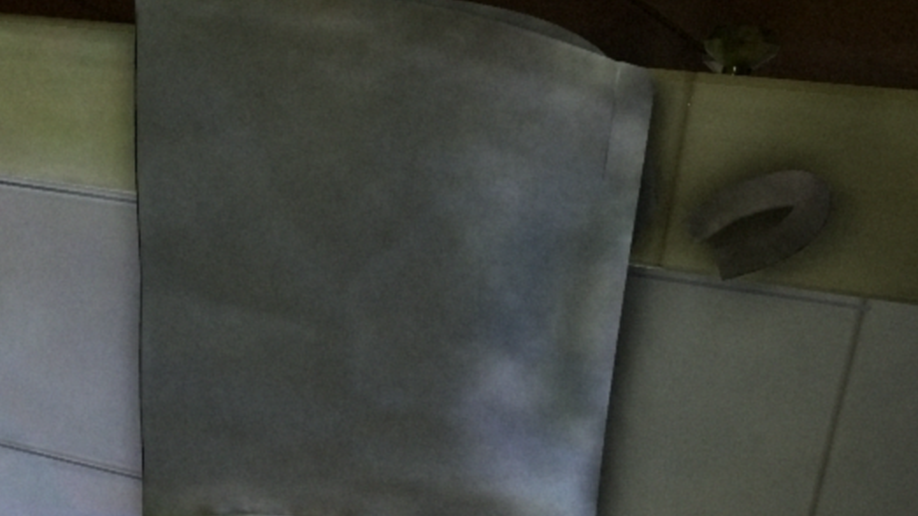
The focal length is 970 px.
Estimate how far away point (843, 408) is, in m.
0.29
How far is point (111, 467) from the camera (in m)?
0.38
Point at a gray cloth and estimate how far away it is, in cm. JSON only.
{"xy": [397, 327], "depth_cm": 30.7}
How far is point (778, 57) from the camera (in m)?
1.08
